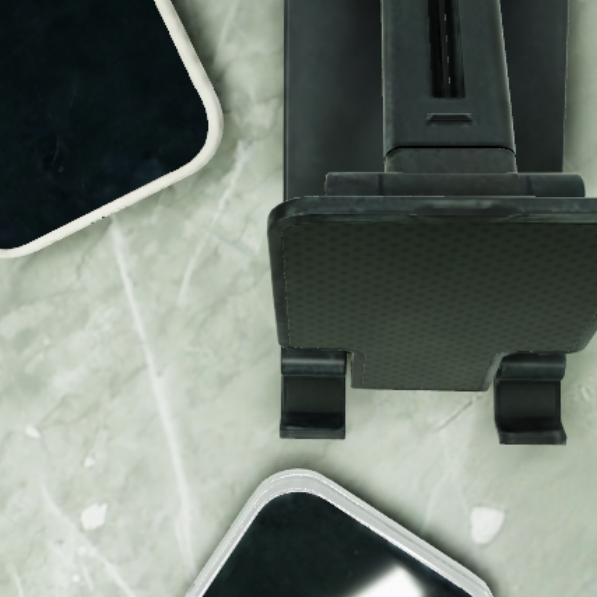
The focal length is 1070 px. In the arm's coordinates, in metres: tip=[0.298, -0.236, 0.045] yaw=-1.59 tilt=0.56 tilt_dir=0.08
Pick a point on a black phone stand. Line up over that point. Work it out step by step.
Black phone stand: pixel (460, 85)
Spot straight below the gripper: (337, 342)
Error right in the image ≈ 0.026 m
Error up in the image ≈ 0.056 m
Image right, in the arm's axes = (cos(yaw), sin(yaw)) = (cos(-1.59), sin(-1.59)) = (-0.019, -1.000)
Image up, in the arm's axes = (-sin(yaw), cos(yaw)) = (1.000, -0.019)
Move = error right · image right + error up · image up = 0.026 · (-0.019, -1.000) + 0.056 · (1.000, -0.019) = (0.056, -0.027) m
Target = tip + move = (0.298, -0.236) + (0.056, -0.027) = (0.354, -0.263) m
Length of the move = √(0.056² + (-0.027)²) = 0.062 m
Already lined up (within 0.02 m)? 0.062 ≥ 0.02, so no
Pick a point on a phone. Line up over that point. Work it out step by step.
Phone: pixel (44, 113)
Spot straight below the gripper: (337, 342)
Error right in the image ≈ -0.075 m
Error up in the image ≈ 0.054 m
Image right, in the arm's axes = (cos(yaw), sin(yaw)) = (cos(-1.59), sin(-1.59)) = (-0.019, -1.000)
Image up, in the arm's axes = (-sin(yaw), cos(yaw)) = (1.000, -0.019)
Move = error right · image right + error up · image up = -0.075 · (-0.019, -1.000) + 0.054 · (1.000, -0.019) = (0.055, 0.074) m
Target = tip + move = (0.298, -0.236) + (0.055, 0.074) = (0.353, -0.162) m
Length of the move = √(0.055² + 0.074²) = 0.092 m
Already lined up (within 0.02 m)? 0.092 ≥ 0.02, so no
